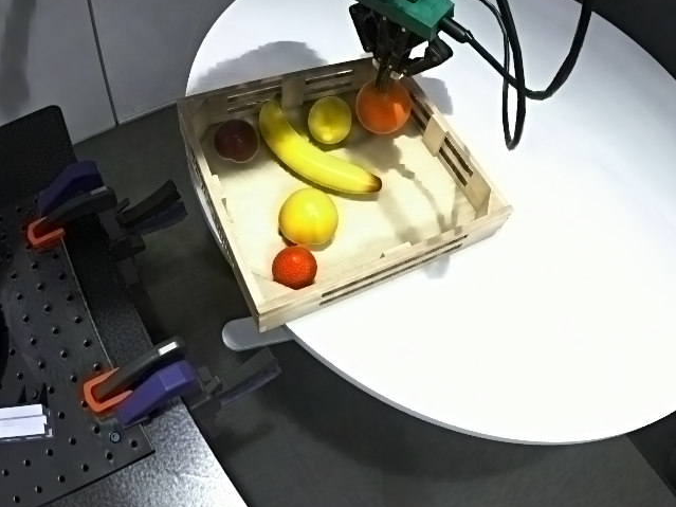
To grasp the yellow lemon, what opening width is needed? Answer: ~5.2 cm
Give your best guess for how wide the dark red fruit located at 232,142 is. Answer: ~5.3 cm
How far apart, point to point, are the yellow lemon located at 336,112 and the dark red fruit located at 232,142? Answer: ~12.8 cm
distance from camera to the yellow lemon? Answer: ~56.6 cm
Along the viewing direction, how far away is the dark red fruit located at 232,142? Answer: ~51.8 cm
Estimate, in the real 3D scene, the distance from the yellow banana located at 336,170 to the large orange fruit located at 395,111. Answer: ~11.1 cm
